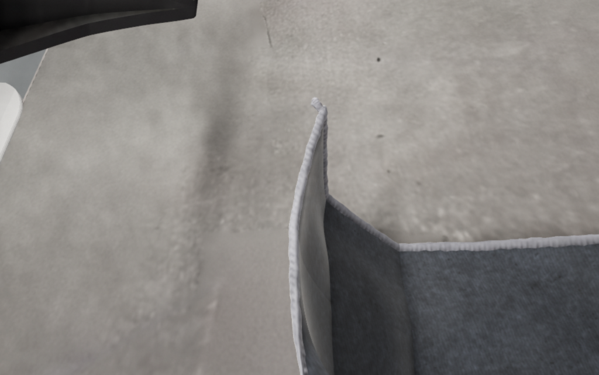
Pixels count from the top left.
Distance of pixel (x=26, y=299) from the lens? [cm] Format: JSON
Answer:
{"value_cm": 26.6}
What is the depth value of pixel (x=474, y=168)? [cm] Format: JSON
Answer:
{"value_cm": 30.1}
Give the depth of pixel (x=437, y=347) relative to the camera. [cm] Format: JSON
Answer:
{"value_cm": 23.5}
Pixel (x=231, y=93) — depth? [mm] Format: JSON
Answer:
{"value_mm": 347}
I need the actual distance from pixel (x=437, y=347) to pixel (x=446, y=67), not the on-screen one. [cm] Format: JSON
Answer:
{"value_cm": 20.4}
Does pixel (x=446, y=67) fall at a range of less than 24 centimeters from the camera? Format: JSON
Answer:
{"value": false}
